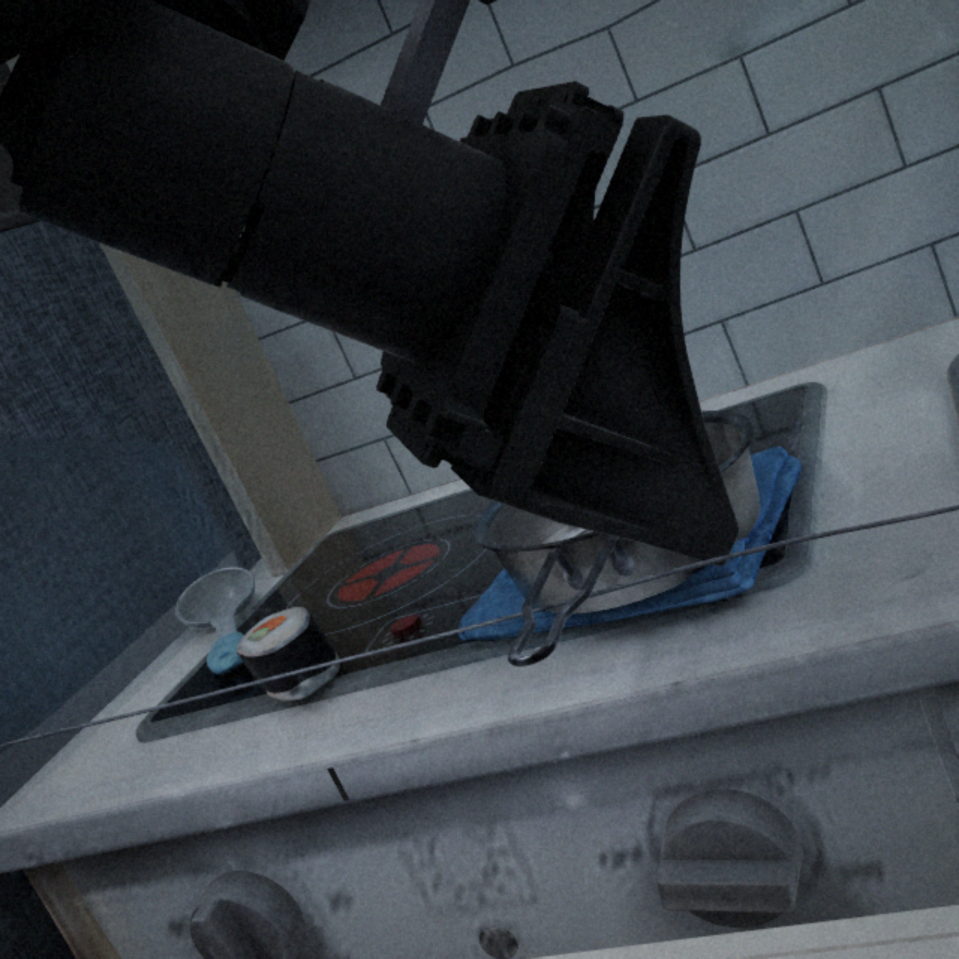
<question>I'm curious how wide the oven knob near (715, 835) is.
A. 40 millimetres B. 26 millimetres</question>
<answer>A</answer>
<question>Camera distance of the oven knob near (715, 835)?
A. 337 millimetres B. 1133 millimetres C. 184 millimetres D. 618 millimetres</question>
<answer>A</answer>
